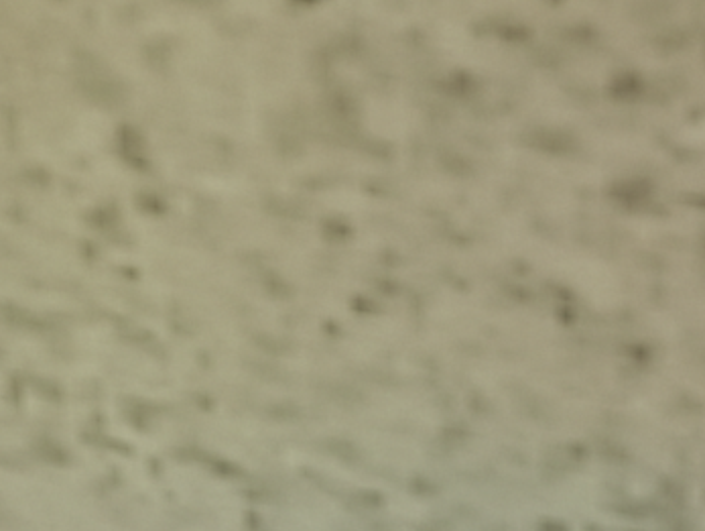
pixel <620, 285> distance from lens (centimeters) = 42.3
pixel <33, 304> distance from lens (centimeters) = 45.0
pixel <667, 430> range from camera (centimeters) = 43.1
estimated 3D distance, pixel <620, 285> to pixel <257, 363> (centimeters) = 5.1
